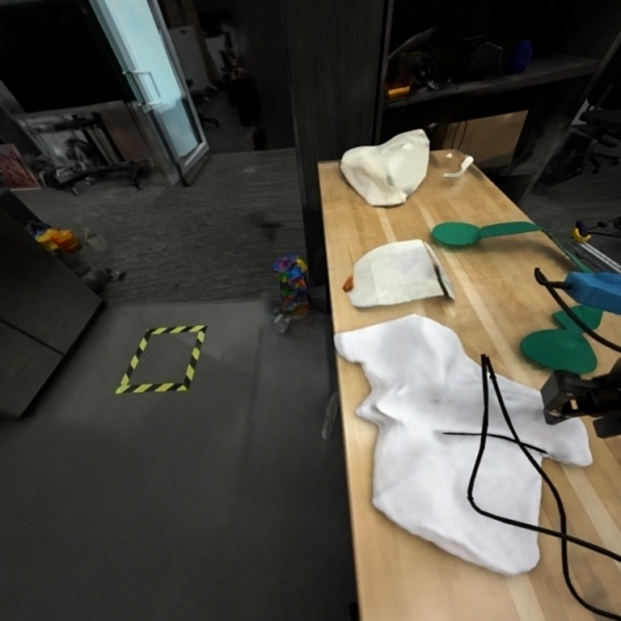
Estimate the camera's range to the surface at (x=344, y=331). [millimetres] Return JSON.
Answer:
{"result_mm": 531}
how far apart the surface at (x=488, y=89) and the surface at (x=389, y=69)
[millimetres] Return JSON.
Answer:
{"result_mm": 460}
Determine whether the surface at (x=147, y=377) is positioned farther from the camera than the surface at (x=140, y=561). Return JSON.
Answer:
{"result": true}
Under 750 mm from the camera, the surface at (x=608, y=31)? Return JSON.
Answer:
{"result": false}
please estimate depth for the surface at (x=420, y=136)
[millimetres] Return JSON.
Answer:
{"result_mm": 980}
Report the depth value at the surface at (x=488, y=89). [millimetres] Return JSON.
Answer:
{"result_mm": 1126}
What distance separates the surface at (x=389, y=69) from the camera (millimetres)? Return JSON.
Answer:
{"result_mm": 1166}
